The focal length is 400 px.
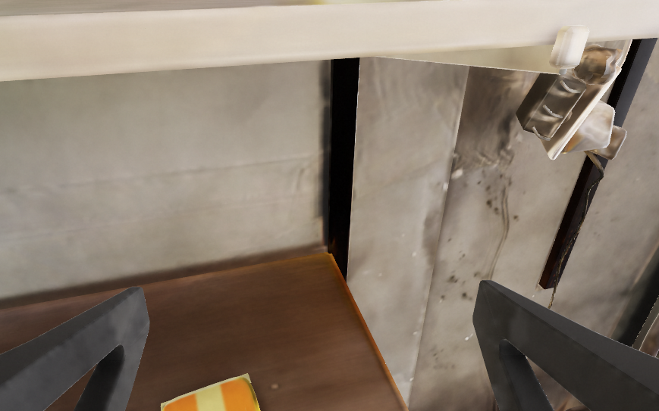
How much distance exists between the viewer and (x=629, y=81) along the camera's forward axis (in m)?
0.575

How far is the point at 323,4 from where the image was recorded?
0.356ft

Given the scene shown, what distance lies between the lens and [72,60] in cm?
9.4

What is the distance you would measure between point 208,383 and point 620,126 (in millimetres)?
659

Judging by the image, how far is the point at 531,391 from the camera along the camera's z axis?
95mm

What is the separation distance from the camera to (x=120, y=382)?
96 millimetres

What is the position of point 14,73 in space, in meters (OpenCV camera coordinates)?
(-0.077, -0.032, 0.092)

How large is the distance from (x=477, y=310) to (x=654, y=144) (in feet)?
2.524

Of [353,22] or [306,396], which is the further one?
[306,396]

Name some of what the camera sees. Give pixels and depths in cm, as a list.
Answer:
- grey shelf (64, 29): 9.0 cm

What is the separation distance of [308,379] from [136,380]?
0.554 ft

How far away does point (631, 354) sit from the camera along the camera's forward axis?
2.73 inches

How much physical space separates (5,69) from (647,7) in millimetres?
194

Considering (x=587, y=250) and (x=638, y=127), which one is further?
(x=587, y=250)

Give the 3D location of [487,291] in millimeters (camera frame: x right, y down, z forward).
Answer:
(39, 21, 104)

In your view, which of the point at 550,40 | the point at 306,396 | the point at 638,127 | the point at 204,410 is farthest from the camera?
the point at 638,127

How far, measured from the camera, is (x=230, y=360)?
16.77 inches

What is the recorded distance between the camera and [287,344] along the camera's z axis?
1.458ft
